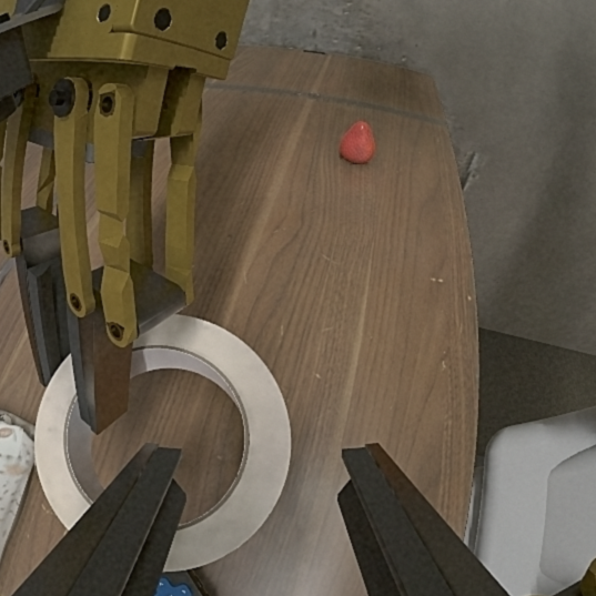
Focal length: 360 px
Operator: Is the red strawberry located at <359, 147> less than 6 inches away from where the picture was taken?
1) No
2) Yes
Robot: 1
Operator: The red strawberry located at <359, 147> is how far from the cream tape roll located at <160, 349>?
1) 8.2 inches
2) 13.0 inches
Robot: 2
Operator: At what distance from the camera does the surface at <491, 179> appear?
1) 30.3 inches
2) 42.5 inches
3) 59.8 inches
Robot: 1
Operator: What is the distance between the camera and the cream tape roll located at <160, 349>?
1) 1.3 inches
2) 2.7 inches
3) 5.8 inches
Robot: 3
